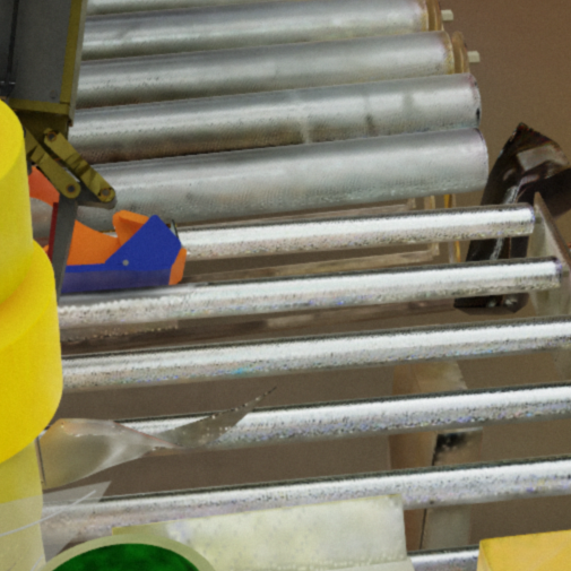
In the depth comparison of the clear plastic wrap at pixel [57, 449] and the metal roller at pixel [491, 404], the closer one is the clear plastic wrap.
The surface at [208, 435] is at a depth of 84.9 cm.
The 3D distance between the clear plastic wrap at pixel [57, 449] and the surface at [401, 360] comes to 40.9 cm.
The distance of the metal roller at pixel [491, 404] from the surface at [204, 251] is about 26.1 cm.
distance from the surface at [152, 253] to the surface at [475, 434] is roughly 28.0 cm
The estimated depth of the surface at [401, 360] from the camera is 118.3 cm.
When the surface at [1, 269] and the surface at [475, 434] are compared by distance to the camera, the closer is the surface at [1, 269].
Along the camera's viewing axis, the surface at [204, 251] is 127.7 cm out.
